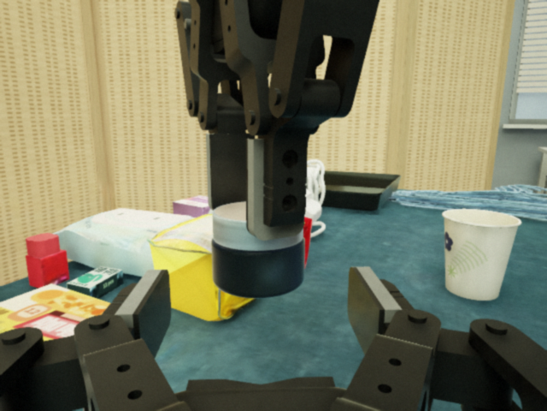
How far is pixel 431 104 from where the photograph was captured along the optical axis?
137.5 centimetres

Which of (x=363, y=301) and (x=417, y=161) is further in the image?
(x=417, y=161)

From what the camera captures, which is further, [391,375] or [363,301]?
[363,301]

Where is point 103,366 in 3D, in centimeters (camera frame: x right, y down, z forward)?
(-3.3, 3.2, 7.8)

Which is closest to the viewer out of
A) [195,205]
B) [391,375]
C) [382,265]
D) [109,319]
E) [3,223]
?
[391,375]

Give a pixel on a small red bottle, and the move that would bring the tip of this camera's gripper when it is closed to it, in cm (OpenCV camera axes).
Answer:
(40, 265), offset (-24.7, 3.2, 28.0)

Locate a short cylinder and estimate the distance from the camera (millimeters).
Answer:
[271,271], 160 millimeters

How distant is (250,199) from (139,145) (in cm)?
135.5

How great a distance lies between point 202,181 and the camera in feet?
4.687

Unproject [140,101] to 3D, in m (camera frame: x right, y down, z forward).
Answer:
(-0.457, -0.357, 1.368)

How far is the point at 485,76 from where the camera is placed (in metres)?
1.464

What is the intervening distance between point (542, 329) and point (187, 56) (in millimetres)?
382

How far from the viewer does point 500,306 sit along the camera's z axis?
0.406 meters

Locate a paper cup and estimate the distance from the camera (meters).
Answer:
(484, 264), 0.406 meters

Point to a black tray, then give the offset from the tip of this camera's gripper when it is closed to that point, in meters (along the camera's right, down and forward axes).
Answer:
(336, 196), offset (0.133, -0.051, 0.657)

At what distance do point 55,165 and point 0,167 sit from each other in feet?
0.507

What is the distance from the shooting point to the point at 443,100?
1.396 m

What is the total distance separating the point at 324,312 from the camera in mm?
392

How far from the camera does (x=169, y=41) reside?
1.323 m

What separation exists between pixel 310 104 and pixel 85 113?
4.383 ft

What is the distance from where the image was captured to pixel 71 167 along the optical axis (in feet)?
4.124
